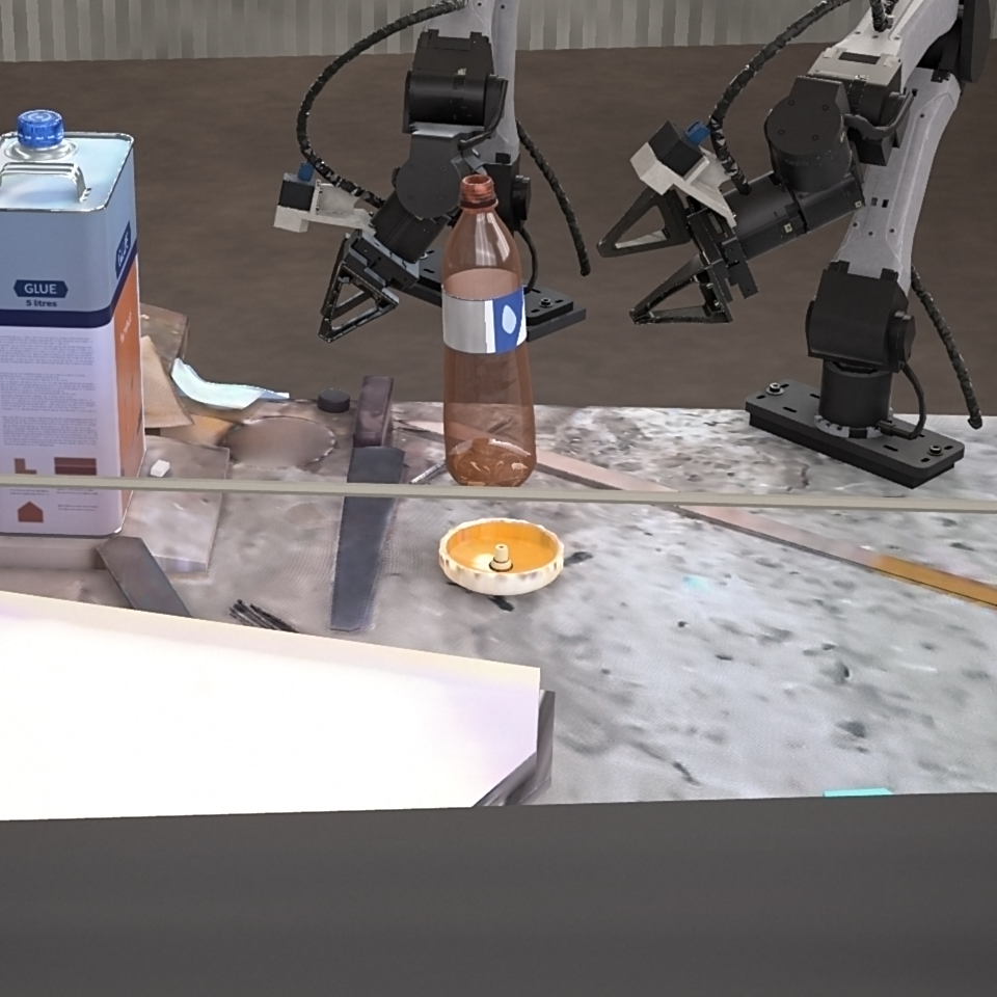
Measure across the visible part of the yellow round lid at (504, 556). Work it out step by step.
Physical size ≈ 10.0 cm
Endpoints: (439, 556), (562, 556)
Apparent size = 562 − 439 = 123 px
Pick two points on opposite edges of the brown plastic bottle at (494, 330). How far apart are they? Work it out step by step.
Physical size ≈ 6.9 cm
Endpoints: (443, 332), (525, 329)
Apparent size = √((525 − 443)² + (332 − 329)²) = 82 px
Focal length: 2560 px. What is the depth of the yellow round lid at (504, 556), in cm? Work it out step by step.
Distance = focal length × physical size ÷ apparent size = 2560 × 10.0 ÷ 123 = 208.1 cm
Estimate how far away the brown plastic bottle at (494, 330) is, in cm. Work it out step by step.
Distance = focal length × physical size ÷ apparent size = 2560 × 6.9 ÷ 82 = 215.4 cm
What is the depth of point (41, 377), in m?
2.046
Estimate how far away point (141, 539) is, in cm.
209.9
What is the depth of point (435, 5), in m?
2.189
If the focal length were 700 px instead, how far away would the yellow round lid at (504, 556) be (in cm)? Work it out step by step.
Distance = focal length × physical size ÷ apparent size = 700 × 10.0 ÷ 123 = 56.9 cm
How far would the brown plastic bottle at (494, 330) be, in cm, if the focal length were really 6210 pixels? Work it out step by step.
Distance = focal length × physical size ÷ apparent size = 6210 × 6.9 ÷ 82 = 522.5 cm
